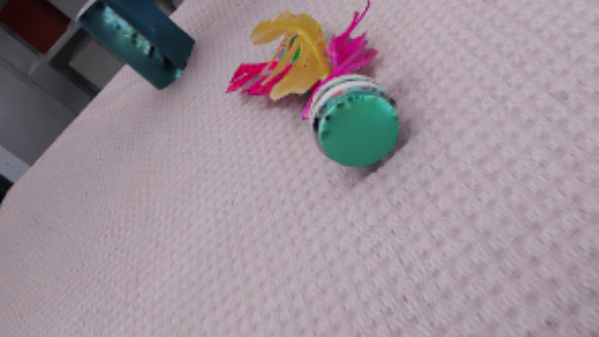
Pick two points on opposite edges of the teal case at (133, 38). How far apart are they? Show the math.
Actual span ≈ 6.3 cm
Opposite edges: (117, 56), (160, 9)
Apparent span = √((160 − 117)² + (56 − 9)²) = 64 px
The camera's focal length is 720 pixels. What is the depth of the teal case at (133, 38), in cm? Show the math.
Distance from the camera = focal length × actual span / apparent span = 720 × 6.3 / 64 = 70.9 cm
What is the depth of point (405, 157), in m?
0.321
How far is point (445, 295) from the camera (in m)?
0.249
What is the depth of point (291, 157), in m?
0.404
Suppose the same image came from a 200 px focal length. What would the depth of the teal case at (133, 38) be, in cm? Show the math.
Distance from the camera = focal length × actual span / apparent span = 200 × 6.3 / 64 = 19.7 cm
